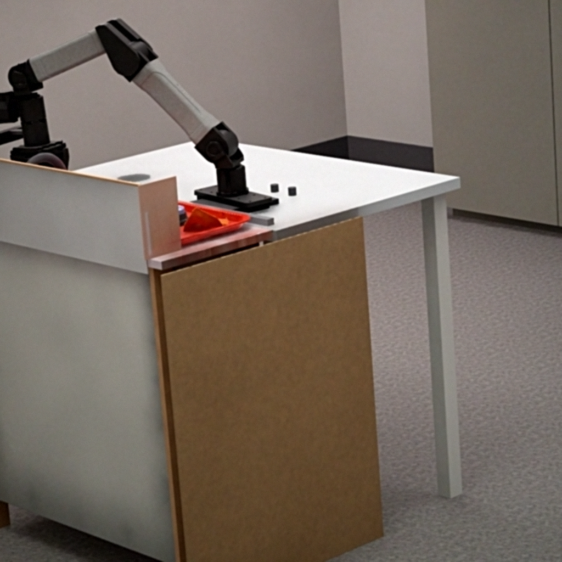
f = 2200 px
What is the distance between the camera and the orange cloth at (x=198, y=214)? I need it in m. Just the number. 4.45
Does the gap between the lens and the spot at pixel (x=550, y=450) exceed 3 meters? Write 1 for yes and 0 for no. 1
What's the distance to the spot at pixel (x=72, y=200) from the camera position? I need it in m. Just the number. 4.46
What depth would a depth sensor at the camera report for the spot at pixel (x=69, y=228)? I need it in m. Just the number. 4.49
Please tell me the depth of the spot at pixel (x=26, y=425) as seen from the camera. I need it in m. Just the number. 4.81
